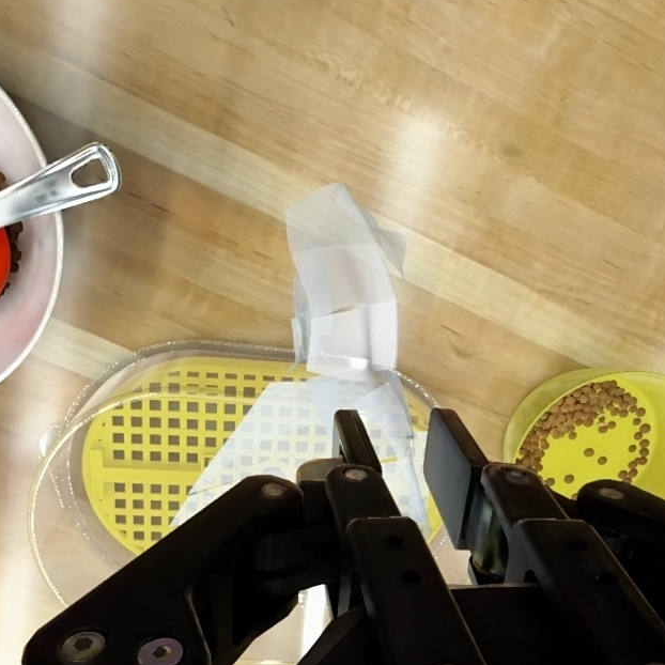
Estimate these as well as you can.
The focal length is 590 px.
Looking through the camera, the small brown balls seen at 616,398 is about 14.3 in away.
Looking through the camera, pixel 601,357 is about 14.3 in away.
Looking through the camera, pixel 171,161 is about 12.7 in away.
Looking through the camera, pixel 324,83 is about 12.5 in away.
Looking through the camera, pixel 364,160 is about 12.9 in away.
